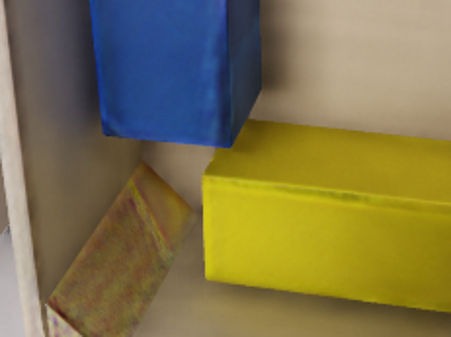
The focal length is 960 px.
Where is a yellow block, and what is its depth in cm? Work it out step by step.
Location: (323, 207)
Endpoints: (328, 295), (346, 130)
Apparent span = √((346 - 328)² + (295 - 130)²) = 166 px
True span ≈ 3.8 cm
Distance = focal length × true span / apparent span = 960 × 3.8 / 166 = 22.0 cm
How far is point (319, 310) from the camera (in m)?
0.214
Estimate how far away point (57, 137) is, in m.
0.190
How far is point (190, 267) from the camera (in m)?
0.225
